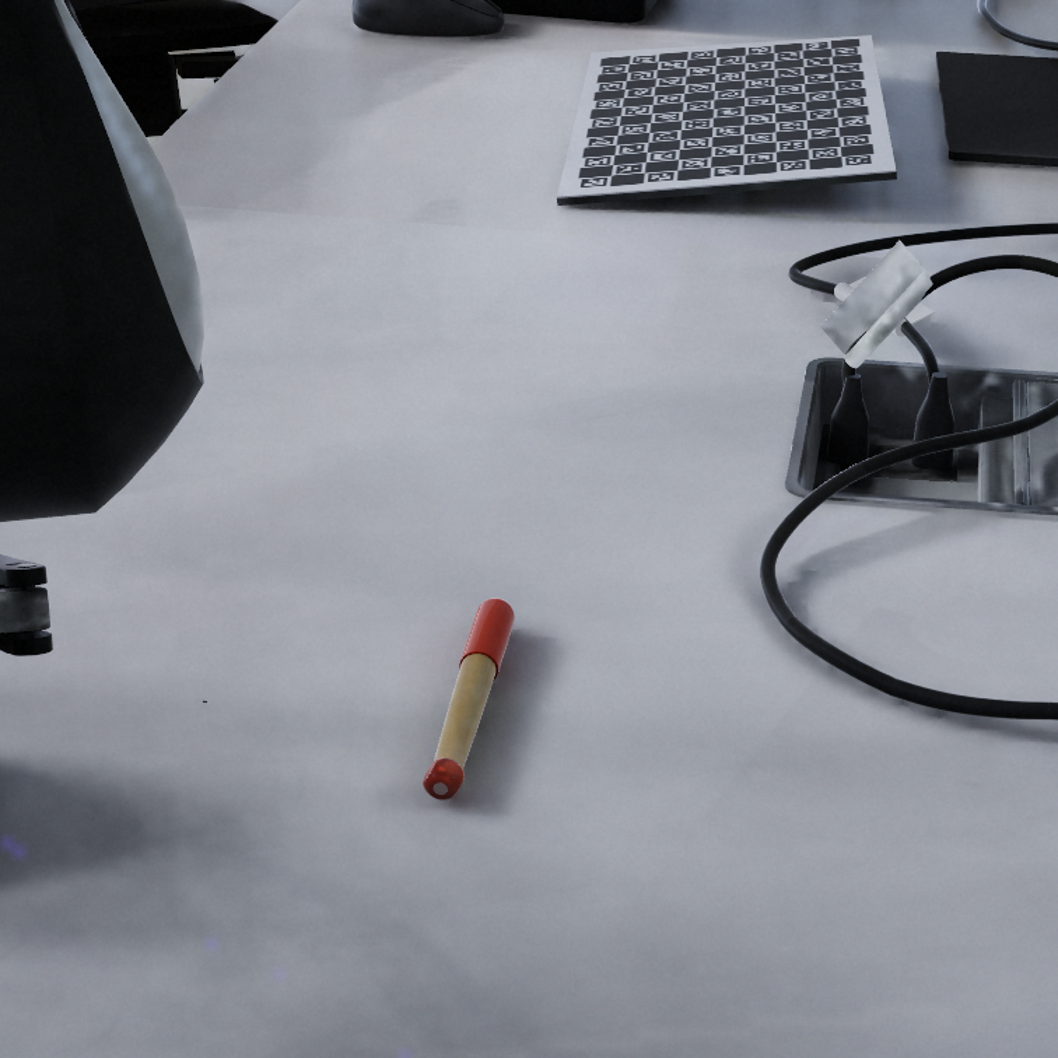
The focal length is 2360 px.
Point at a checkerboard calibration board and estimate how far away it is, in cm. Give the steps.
Position in the image: (763, 105)
Edge pixels: (572, 129), (884, 105)
Span in pixels = √((884 − 572)² + (129 − 105)²) = 313 px
True span ≈ 20.4 cm
Distance = focal length × true span ÷ span in pixels = 2360 × 20.4 ÷ 313 = 153.8 cm
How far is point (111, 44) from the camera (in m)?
2.566
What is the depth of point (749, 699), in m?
0.928
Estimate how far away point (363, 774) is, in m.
0.868
